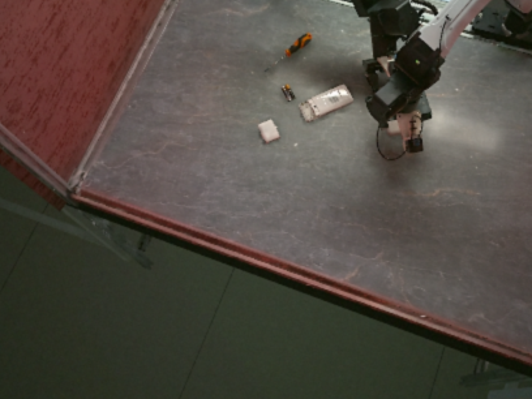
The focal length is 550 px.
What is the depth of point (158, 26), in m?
1.518
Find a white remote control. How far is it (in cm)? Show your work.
Location: (337, 101)
Opposite edges: (302, 113), (349, 93)
Size in the image = √((349 − 302)² + (113 − 93)²) = 51 px
Real size ≈ 12.5 cm
Distance from the camera = focal length × real size / size in the image = 550 × 12.5 / 51 = 134.8 cm
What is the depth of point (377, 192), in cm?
127.4
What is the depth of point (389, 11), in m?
1.188
